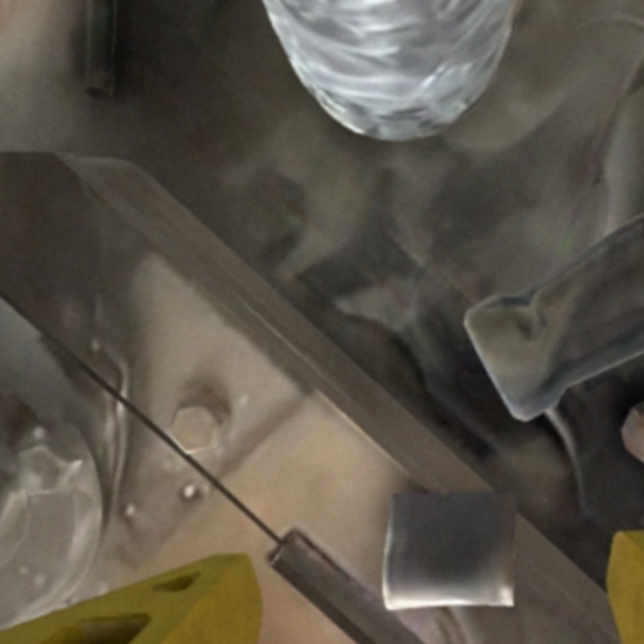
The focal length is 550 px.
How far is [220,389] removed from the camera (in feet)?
0.509

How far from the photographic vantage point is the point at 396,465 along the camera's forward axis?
0.462 ft

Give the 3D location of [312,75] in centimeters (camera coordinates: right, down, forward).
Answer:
(0.1, -6.4, 17.2)

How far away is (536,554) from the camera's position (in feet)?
0.487

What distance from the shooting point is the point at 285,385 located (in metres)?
0.151

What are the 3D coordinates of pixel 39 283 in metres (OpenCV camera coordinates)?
(-0.072, -0.006, 0.169)

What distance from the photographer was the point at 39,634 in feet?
0.222

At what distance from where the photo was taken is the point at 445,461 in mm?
163

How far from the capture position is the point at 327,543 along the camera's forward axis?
14.2 cm

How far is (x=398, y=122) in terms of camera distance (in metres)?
0.175

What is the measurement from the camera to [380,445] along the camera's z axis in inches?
5.64
